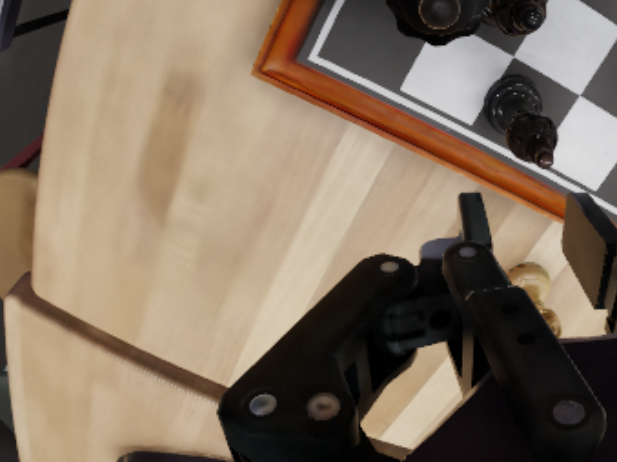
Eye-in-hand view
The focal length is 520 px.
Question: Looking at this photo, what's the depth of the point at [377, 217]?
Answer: About 0.299 metres.

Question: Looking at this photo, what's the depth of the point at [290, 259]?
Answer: About 0.326 metres.

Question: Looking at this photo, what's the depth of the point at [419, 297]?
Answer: About 0.114 metres.

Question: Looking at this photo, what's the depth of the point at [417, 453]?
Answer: About 0.072 metres.

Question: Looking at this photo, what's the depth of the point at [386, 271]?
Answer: About 0.114 metres.

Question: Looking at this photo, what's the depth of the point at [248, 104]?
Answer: About 0.277 metres.

